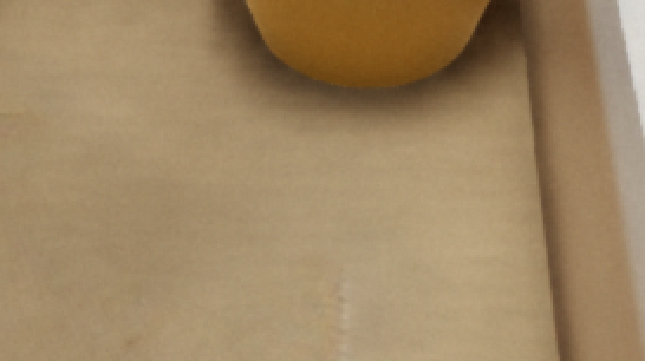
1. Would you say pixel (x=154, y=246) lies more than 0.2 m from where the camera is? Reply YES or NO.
YES
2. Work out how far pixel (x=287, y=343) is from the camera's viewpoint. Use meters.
Approximately 0.293 m
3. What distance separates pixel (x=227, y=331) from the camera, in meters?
Approximately 0.296 m
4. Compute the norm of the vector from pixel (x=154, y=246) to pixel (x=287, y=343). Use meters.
Approximately 0.041 m
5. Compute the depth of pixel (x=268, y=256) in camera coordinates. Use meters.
Approximately 0.311 m
